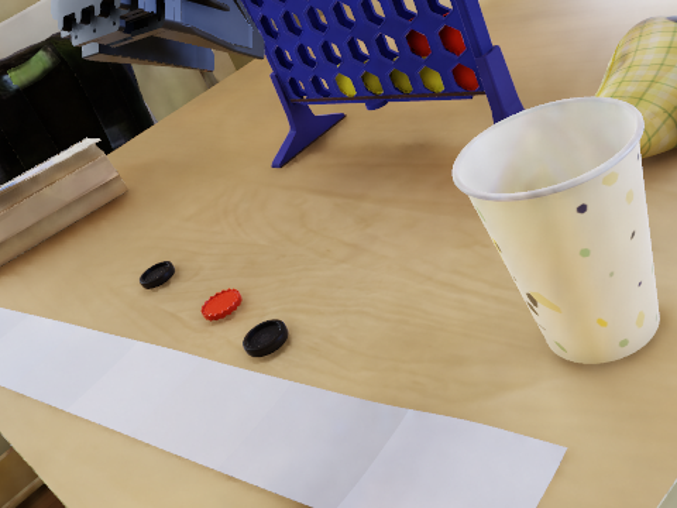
The distance from the camera to the black chip at (257, 337) is 53.5 centimeters.
The depth of the white patterned paper cup at (571, 223) is 34.2 centimeters.
In camera coordinates, the blue gameboard at (377, 47) has a depth of 65.3 centimeters.
The picture puts the surface at (590, 443) at a depth of 35.6 centimeters.
The camera is separated from the white paper strip at (306, 433) by 43.9 centimeters.
